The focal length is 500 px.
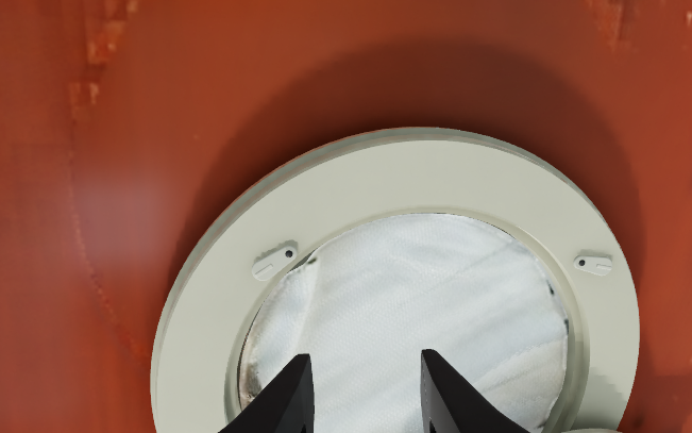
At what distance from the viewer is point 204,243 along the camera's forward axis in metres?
0.207

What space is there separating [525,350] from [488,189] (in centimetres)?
9.0

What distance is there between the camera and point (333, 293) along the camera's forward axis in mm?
225

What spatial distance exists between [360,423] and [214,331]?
3.45 inches

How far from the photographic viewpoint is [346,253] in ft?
0.720

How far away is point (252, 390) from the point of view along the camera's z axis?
226 mm

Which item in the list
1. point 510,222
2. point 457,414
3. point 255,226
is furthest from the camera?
point 510,222

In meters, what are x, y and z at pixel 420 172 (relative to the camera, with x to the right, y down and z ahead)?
(0.031, -0.018, 0.206)

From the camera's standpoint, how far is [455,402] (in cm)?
7.7

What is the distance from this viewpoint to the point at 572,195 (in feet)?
0.717

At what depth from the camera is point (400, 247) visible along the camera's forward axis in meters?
0.223

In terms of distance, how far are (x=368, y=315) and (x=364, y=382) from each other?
35 mm

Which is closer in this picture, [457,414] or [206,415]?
[457,414]

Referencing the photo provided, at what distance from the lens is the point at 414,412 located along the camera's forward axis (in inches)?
9.61

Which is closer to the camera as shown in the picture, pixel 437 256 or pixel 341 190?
pixel 341 190

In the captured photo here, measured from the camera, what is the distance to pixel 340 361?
234 millimetres

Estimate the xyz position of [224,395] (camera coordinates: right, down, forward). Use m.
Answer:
(-0.054, 0.079, 0.222)

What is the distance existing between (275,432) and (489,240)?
0.587ft

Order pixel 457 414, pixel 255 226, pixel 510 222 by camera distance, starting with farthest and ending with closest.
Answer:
1. pixel 510 222
2. pixel 255 226
3. pixel 457 414

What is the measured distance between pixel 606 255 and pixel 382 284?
106 mm

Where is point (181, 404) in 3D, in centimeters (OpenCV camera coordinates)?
(-7.0, 8.0, 21.4)

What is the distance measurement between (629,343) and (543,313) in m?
0.046
